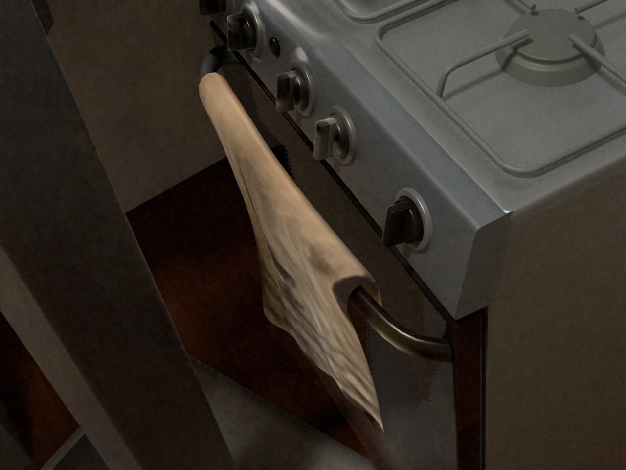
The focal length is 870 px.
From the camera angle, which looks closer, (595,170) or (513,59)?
(595,170)

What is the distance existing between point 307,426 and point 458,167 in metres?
0.785

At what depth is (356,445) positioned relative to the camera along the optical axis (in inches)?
59.78

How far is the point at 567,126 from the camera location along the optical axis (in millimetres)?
687

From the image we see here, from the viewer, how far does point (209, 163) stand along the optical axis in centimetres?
203.3

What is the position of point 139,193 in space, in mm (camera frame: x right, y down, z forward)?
(-392, -94, 1962)

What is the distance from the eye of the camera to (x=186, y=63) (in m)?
1.827

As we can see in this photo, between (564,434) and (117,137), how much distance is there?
3.948ft

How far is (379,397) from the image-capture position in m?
1.076

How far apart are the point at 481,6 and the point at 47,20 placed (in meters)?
0.629

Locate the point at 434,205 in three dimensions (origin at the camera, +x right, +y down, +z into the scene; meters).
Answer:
(0.092, -0.022, 0.659)

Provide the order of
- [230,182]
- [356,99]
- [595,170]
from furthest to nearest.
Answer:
1. [230,182]
2. [356,99]
3. [595,170]

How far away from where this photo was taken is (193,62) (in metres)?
1.836

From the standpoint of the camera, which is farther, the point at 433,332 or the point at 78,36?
the point at 78,36

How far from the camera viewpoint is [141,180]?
1944mm

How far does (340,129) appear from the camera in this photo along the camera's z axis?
2.441 ft

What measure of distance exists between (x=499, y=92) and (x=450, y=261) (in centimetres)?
15.9
